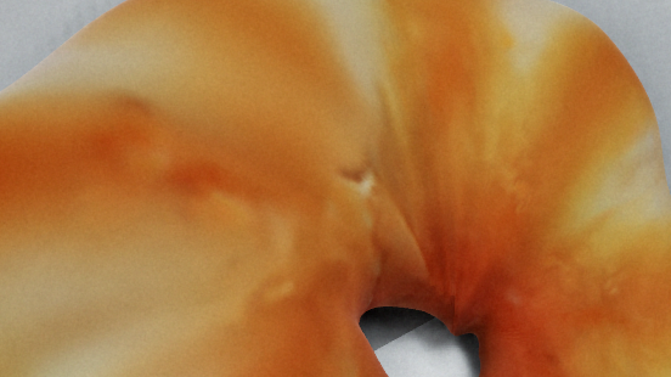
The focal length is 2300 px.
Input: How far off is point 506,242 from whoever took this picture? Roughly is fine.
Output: 31 centimetres
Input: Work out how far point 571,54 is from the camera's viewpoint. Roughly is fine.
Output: 31 centimetres
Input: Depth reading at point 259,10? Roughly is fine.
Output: 30 centimetres
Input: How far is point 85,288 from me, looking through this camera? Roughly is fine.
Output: 28 centimetres
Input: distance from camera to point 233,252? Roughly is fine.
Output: 28 centimetres
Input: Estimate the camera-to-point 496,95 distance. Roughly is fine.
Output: 31 centimetres
